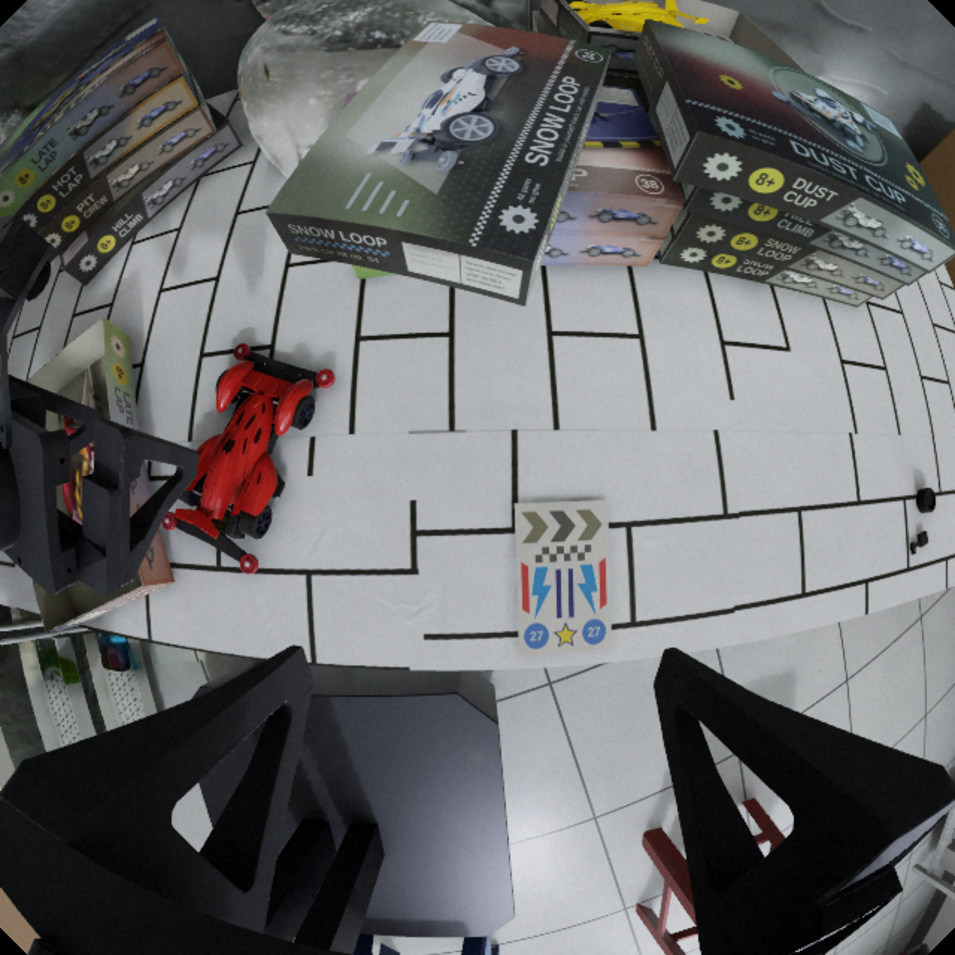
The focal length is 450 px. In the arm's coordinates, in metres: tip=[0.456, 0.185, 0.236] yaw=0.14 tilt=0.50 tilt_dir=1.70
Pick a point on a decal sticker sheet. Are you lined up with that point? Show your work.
Decal sticker sheet: pixel (555, 594)
Where the gripper would land: (481, 593)
Error right in the picture ≈ 0.047 m
Error up in the picture ≈ -0.001 m
Picture right, in the arm's axes = (cos(yaw), sin(yaw)) = (cos(0.14), sin(0.14)) = (0.990, 0.140)
Picture up, in the arm's axes = (-sin(yaw), cos(yaw)) = (-0.140, 0.990)
Move = error right × picture right + error up × picture up = 0.047 × (0.990, 0.140) + (-0.001) × (-0.140, 0.990) = (0.047, 0.006) m
New position = tip + move = (0.456, 0.185) + (0.047, 0.006) = (0.503, 0.191) m
Distance to move = √(0.047² + 0.006²) = 0.047 m
Lined up (within 0.02 m)? 0.047 ≥ 0.02, so no
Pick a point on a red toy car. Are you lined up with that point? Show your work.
Red toy car: pixel (239, 470)
Where the gripper would land: (481, 593)
Error right in the picture ≈ -0.159 m
Error up in the picture ≈ 0.074 m
Picture right, in the arm's axes = (cos(yaw), sin(yaw)) = (cos(0.14), sin(0.14)) = (0.990, 0.140)
Picture up, in the arm's axes = (-sin(yaw), cos(yaw)) = (-0.140, 0.990)
Move = error right × picture right + error up × picture up = -0.159 × (0.990, 0.140) + 0.074 × (-0.140, 0.990) = (-0.168, 0.051) m
New position = tip + move = (0.456, 0.185) + (-0.168, 0.051) = (0.288, 0.236) m
Distance to move = √((-0.168)² + 0.051²) = 0.176 m
Lined up (within 0.02 m)? 0.176 ≥ 0.02, so no
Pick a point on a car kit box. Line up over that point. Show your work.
Car kit box: pixel (557, 252)
Where the gripper would land: (481, 593)
Error right in the picture ≈ 0.053 m
Error up in the picture ≈ 0.236 m
Picture right, in the arm's axes = (cos(yaw), sin(yaw)) = (cos(0.14), sin(0.14)) = (0.990, 0.140)
Picture up, in the arm's axes = (-sin(yaw), cos(yaw)) = (-0.140, 0.990)
Move = error right × picture right + error up × picture up = 0.053 × (0.990, 0.140) + 0.236 × (-0.140, 0.990) = (0.019, 0.241) m
New position = tip + move = (0.456, 0.185) + (0.019, 0.241) = (0.475, 0.426) m
Distance to move = √(0.019² + 0.241²) = 0.242 m
Lined up to begin with (within 0.02 m)? 0.242 ≥ 0.02, so no
